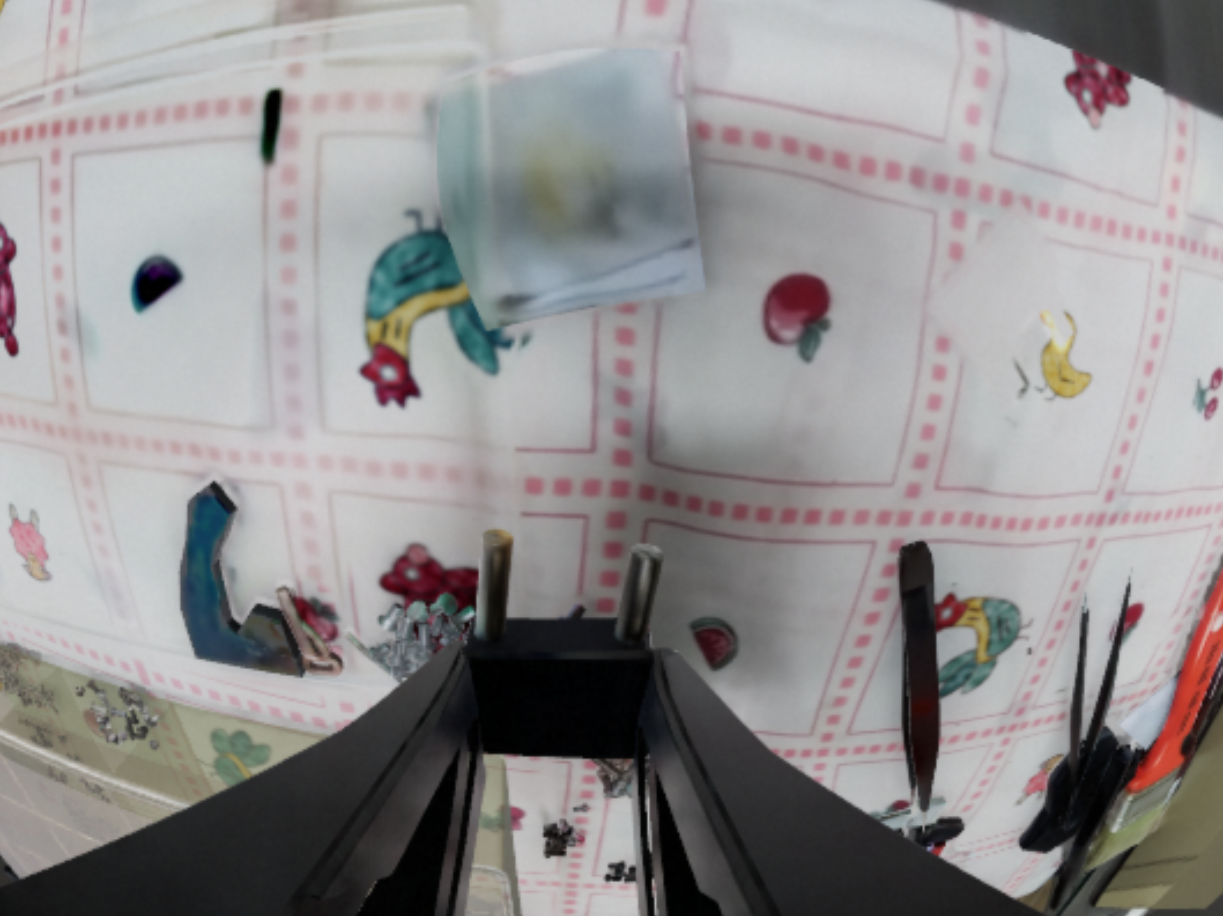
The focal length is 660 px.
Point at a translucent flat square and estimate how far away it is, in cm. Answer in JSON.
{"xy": [532, 158], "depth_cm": 12.1}
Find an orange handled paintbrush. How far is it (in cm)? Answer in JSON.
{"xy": [1143, 815], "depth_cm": 18.6}
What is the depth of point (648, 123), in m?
0.12
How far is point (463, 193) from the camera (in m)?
0.12
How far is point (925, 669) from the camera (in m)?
0.15
